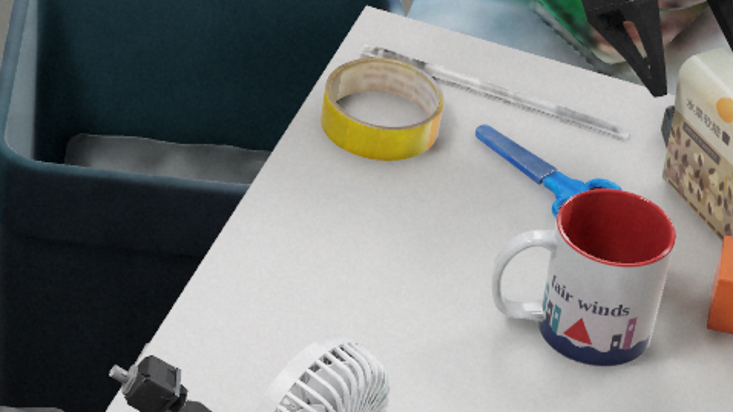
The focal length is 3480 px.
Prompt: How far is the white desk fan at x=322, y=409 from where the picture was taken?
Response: About 2.08 m from the camera.

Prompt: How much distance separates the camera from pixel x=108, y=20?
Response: Close to 3.14 m.

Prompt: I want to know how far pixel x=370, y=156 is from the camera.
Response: Close to 2.57 m.

